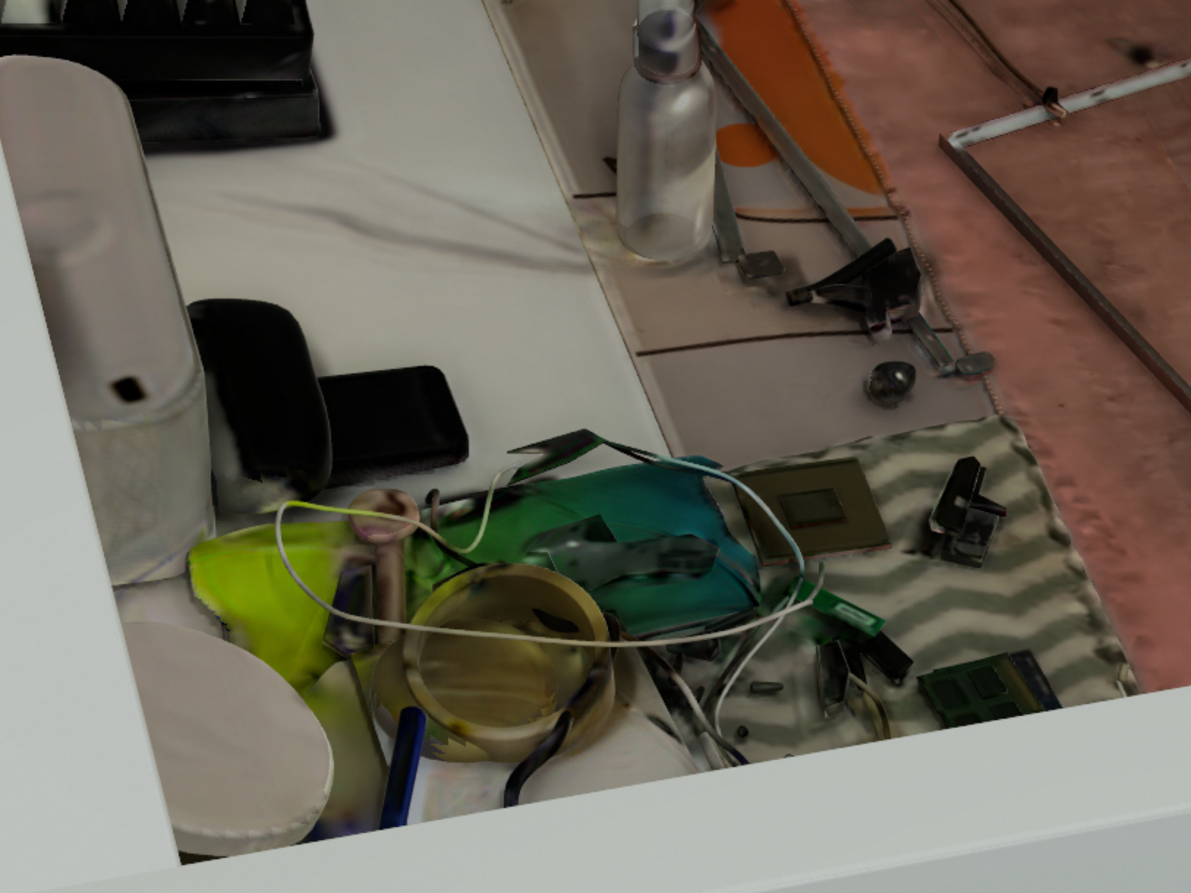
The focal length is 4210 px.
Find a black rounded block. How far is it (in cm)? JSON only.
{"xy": [309, 434], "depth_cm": 122.8}
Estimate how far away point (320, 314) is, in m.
1.32
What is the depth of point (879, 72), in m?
1.41
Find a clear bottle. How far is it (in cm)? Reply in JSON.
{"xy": [676, 230], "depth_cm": 132.6}
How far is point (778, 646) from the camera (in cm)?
120.5
